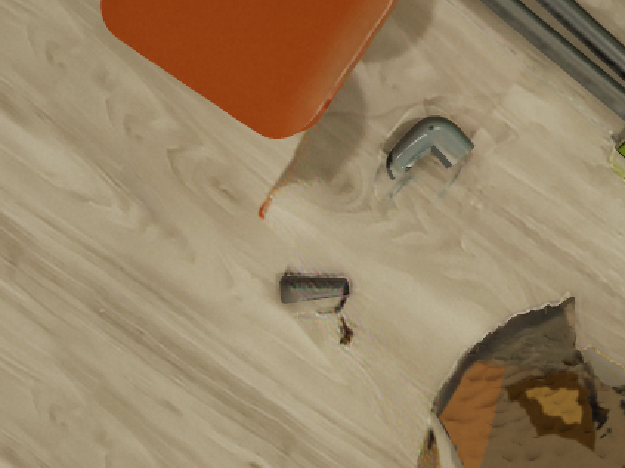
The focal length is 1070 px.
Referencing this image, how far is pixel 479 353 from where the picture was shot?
51.66 inches

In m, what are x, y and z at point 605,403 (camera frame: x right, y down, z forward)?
(0.335, 0.195, 1.243)

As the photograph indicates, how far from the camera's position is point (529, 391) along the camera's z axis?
1273mm

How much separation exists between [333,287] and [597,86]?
381 millimetres

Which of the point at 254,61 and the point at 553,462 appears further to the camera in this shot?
the point at 553,462

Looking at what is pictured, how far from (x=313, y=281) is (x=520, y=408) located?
0.941 ft

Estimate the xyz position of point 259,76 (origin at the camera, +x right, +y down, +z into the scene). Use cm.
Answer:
(-4.8, -14.3, 96.9)

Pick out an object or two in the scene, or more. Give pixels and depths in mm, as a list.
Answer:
- orange tub (247, 37): 963 mm
- gray pipe elbow (441, 132): 1231 mm

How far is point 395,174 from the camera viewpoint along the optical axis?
4.125ft

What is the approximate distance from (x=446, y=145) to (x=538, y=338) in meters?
0.264

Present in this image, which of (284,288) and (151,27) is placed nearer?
(151,27)

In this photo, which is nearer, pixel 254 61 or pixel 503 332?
pixel 254 61

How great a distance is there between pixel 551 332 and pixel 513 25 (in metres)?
0.367

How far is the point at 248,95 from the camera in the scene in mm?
973

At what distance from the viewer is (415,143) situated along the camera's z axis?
4.069 feet

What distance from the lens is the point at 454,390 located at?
1.317 metres

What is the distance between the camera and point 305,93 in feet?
3.184

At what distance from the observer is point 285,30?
0.960 meters
